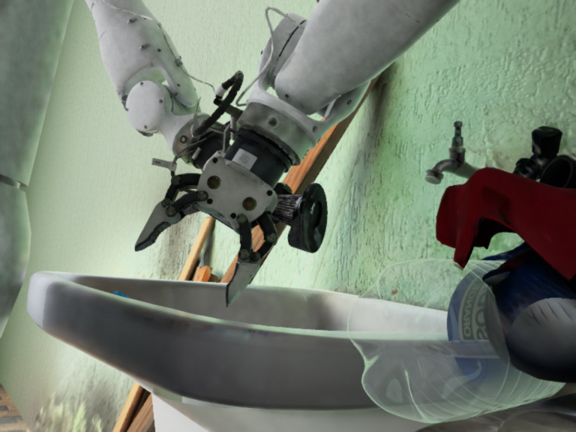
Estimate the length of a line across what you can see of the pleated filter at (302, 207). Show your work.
Physical size ≈ 9.1 cm
Opposite edges: (291, 246), (310, 183)
Size in the image = √((310 - 291)² + (246 - 183)²) = 66 px
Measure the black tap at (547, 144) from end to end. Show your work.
Physical size ≈ 3.4 cm
Opposite edges: (547, 126), (547, 157)
Size in the image = 157 - 126 = 31 px
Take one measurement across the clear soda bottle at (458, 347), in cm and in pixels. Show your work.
Physical size ≈ 8.3 cm
Opposite edges: (438, 258), (475, 416)
Size in the image = √((475 - 438)² + (416 - 258)²) = 162 px
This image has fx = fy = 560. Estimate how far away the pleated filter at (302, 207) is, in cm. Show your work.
Depth = focal length · physical size / size in the image = 560 · 9.1 / 66 = 77.2 cm
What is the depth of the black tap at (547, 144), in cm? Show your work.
Depth = focal length · physical size / size in the image = 560 · 3.4 / 31 = 61.4 cm
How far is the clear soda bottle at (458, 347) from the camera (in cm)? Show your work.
Depth = focal length · physical size / size in the image = 560 · 8.3 / 162 = 28.7 cm
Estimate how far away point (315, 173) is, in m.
0.88
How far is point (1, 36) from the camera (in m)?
0.33
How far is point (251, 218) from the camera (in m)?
0.51
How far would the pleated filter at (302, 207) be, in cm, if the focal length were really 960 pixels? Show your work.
Depth = focal length · physical size / size in the image = 960 · 9.1 / 66 = 132.4 cm
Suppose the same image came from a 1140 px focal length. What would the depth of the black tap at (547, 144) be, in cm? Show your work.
Depth = focal length · physical size / size in the image = 1140 · 3.4 / 31 = 125.0 cm
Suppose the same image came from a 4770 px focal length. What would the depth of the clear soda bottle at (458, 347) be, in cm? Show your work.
Depth = focal length · physical size / size in the image = 4770 · 8.3 / 162 = 244.4 cm
